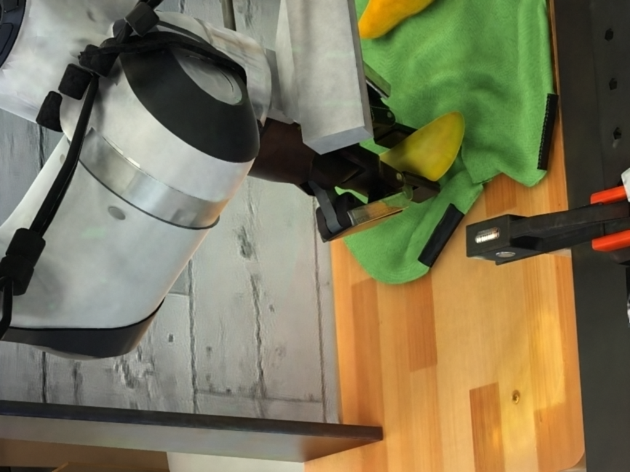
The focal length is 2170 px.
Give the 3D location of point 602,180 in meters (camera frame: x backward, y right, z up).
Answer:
(-1.071, 0.142, 0.028)

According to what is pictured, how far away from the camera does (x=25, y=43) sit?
3.807ft

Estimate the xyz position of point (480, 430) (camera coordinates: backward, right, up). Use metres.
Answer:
(-1.386, 0.106, -0.125)

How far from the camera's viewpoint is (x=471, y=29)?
4.707 feet

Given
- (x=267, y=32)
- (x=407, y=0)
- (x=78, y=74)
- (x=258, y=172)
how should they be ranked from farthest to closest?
(x=267, y=32) > (x=407, y=0) > (x=258, y=172) > (x=78, y=74)

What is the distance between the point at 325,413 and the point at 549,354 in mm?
219

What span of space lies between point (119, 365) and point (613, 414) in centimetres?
46.5

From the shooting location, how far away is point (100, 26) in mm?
1180

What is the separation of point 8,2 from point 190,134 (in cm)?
13.2

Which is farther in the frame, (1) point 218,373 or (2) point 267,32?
(2) point 267,32

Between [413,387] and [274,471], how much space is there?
116.1cm

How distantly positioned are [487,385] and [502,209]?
4.48 inches

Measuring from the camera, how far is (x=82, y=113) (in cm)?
113.3

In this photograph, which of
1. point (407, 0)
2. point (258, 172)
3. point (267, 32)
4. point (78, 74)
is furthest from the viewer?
point (267, 32)

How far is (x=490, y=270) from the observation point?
139.6 centimetres

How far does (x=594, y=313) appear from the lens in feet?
3.492

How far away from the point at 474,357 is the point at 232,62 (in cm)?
31.7

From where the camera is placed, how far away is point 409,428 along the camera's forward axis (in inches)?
56.94

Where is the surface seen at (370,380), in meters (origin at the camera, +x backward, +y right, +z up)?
(-1.487, 0.038, -0.099)

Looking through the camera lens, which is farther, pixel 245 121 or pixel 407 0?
pixel 407 0

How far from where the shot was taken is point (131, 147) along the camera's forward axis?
1.135 m

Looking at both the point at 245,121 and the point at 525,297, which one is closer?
the point at 245,121

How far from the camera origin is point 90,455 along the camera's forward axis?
2.820 metres
